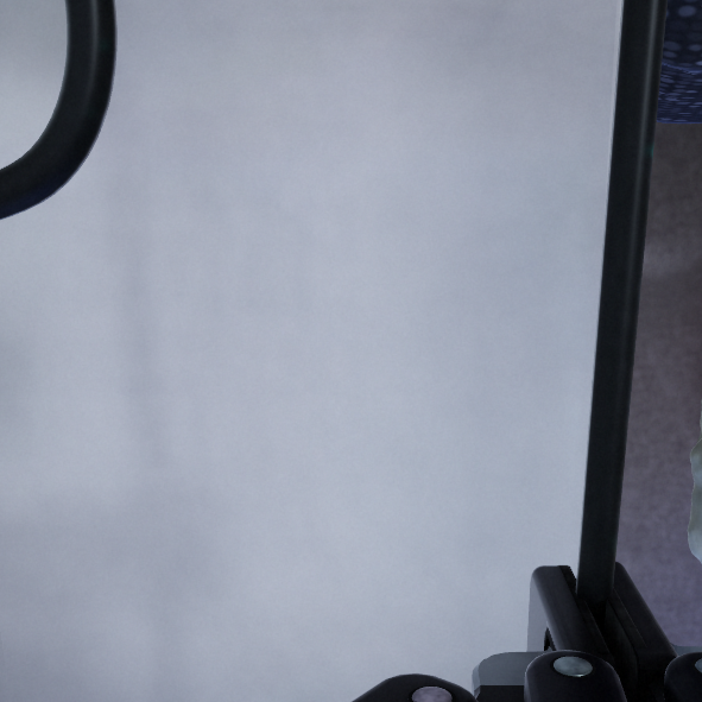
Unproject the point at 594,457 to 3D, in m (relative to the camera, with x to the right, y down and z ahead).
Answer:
(0.036, 0.016, 0.138)

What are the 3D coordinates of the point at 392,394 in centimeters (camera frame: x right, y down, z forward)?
(1.5, 1.6, 34.1)

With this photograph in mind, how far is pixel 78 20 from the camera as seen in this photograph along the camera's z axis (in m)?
0.122

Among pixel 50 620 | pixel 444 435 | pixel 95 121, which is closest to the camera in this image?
pixel 95 121

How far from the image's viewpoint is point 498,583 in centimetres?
34.7

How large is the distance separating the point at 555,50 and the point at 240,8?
0.104 metres

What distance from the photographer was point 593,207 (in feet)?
1.043

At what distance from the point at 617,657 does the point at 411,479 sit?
212mm

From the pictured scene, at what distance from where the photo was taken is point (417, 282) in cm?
33.3

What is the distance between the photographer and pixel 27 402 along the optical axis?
36.8cm

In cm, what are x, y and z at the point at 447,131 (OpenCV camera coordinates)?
(3.2, -7.2, 32.2)

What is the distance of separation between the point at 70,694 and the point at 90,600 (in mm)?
45

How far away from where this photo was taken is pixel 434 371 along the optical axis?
1.106 feet

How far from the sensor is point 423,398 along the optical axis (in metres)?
0.340

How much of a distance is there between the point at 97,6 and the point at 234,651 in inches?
11.72

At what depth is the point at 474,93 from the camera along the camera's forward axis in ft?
1.046

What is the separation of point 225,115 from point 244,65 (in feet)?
0.057

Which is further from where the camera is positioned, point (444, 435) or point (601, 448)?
point (444, 435)

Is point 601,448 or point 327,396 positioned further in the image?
point 327,396

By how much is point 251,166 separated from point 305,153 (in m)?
0.020

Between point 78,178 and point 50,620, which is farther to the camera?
point 50,620

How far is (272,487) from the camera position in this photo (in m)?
0.356

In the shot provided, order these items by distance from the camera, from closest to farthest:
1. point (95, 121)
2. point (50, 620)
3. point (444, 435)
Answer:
point (95, 121) < point (444, 435) < point (50, 620)
